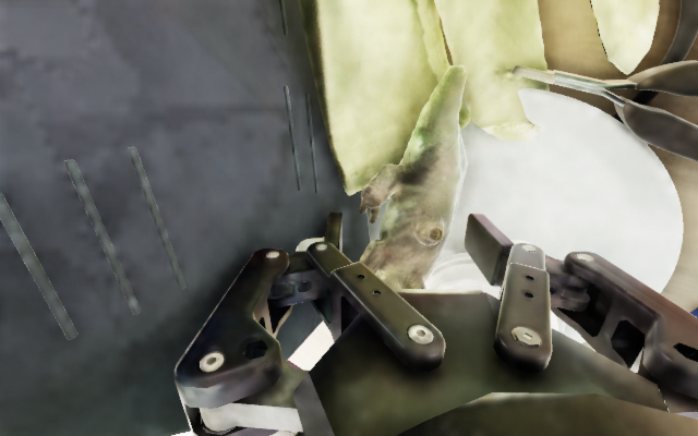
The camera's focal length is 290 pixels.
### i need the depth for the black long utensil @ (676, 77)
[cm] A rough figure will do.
11 cm

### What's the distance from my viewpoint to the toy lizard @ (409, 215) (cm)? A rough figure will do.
15 cm

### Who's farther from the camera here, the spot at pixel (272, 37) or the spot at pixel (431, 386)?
the spot at pixel (272, 37)

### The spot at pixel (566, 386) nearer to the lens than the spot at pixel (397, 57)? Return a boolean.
true

